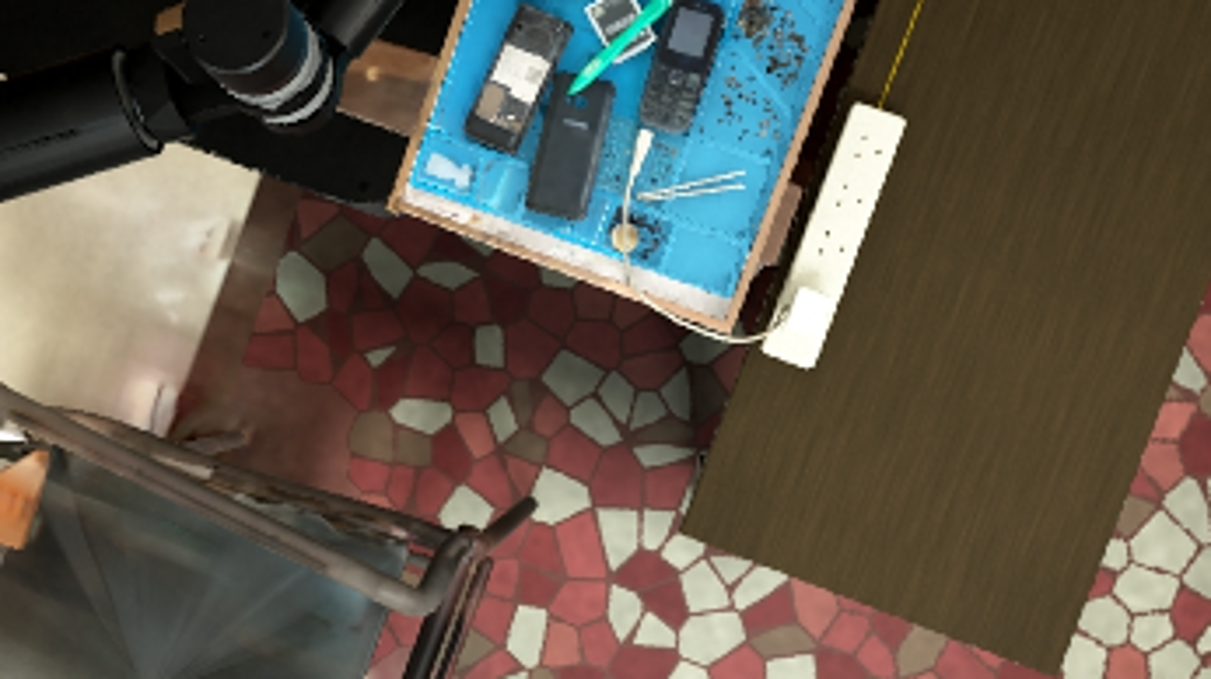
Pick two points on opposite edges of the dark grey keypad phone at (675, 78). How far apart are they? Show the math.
Actual size ≈ 11.3 cm
Endpoints: (659, 128), (702, 0)
Apparent size = √((702 - 659)² + (128 - 0)²) = 135 px
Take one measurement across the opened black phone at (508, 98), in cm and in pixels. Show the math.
Actual size ≈ 12.3 cm
Endpoints: (486, 146), (547, 14)
Apparent size = √((547 - 486)² + (146 - 14)²) = 145 px
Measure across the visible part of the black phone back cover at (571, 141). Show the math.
Actual size ≈ 11.6 cm
Endpoints: (553, 216), (585, 84)
Apparent size = √((585 - 553)² + (216 - 84)²) = 136 px
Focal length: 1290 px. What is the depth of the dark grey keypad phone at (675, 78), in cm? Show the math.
Distance from the camera = focal length × actual size / apparent size = 1290 × 11.3 / 135 = 108.0 cm
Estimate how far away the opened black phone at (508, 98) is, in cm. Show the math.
Distance from the camera = focal length × actual size / apparent size = 1290 × 12.3 / 145 = 109.4 cm
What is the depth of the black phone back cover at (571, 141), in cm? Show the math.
Distance from the camera = focal length × actual size / apparent size = 1290 × 11.6 / 136 = 110.0 cm
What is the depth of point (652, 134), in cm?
109.2
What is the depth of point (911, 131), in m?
1.279
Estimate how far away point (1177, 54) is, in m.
1.257
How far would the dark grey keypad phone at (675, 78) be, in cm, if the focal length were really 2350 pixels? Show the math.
Distance from the camera = focal length × actual size / apparent size = 2350 × 11.3 / 135 = 196.7 cm
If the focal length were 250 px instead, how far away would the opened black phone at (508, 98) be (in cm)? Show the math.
Distance from the camera = focal length × actual size / apparent size = 250 × 12.3 / 145 = 21.2 cm
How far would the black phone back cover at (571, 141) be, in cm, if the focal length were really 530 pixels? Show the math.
Distance from the camera = focal length × actual size / apparent size = 530 × 11.6 / 136 = 45.2 cm
